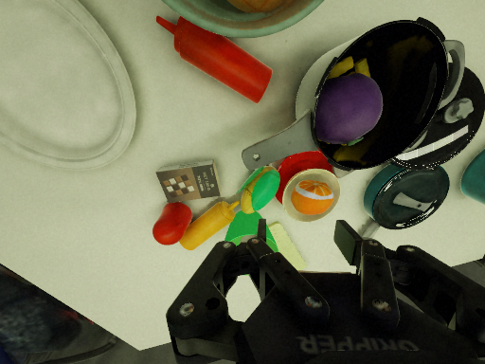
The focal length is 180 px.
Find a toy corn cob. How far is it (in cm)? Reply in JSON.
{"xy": [251, 198], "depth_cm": 24.2}
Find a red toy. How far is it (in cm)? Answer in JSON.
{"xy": [182, 217], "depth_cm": 25.9}
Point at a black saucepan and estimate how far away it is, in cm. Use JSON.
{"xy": [407, 76], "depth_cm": 18.1}
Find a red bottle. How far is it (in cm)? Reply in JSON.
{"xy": [209, 48], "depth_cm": 16.6}
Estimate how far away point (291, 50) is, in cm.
20.0
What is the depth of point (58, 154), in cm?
21.9
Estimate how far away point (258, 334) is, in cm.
6.5
